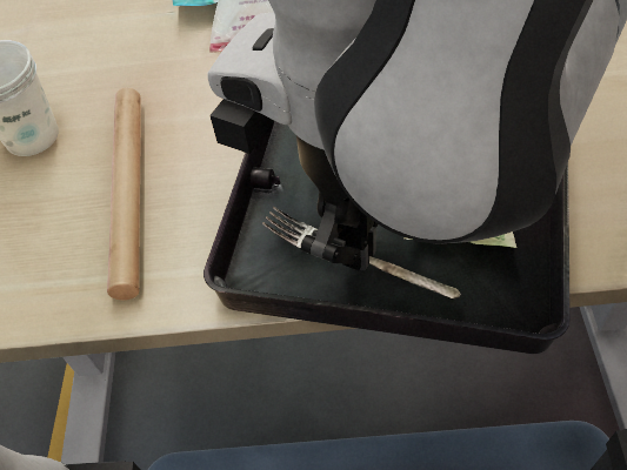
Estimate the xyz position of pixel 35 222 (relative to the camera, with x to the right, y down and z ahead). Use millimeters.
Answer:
(-260, -12, 644)

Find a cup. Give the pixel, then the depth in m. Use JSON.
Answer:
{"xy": [9, 64], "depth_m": 0.675}

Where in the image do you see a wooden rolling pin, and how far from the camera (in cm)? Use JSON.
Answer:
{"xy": [124, 259], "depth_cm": 58.0}

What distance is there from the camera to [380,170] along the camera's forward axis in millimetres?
254

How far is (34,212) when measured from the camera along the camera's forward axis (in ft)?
2.139

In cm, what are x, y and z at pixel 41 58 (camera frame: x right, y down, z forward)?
(-31.0, -20.2, 78.4)

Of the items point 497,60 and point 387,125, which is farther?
point 387,125

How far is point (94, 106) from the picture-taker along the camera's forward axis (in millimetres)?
731

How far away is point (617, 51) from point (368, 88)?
574 millimetres

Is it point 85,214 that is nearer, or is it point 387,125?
point 387,125

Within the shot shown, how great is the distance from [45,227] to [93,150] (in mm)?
98

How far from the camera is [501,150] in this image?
233mm

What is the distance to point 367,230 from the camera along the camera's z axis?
0.501m

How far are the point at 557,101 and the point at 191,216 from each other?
0.448m

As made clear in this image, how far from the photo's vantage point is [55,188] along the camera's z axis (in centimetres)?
66.7

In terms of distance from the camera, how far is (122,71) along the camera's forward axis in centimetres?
76.0

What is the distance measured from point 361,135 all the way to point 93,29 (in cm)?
65.2

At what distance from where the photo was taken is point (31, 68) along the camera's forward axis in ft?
2.092

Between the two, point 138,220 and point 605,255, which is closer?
point 605,255

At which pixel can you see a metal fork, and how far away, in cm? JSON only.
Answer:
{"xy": [411, 279], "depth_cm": 55.4}
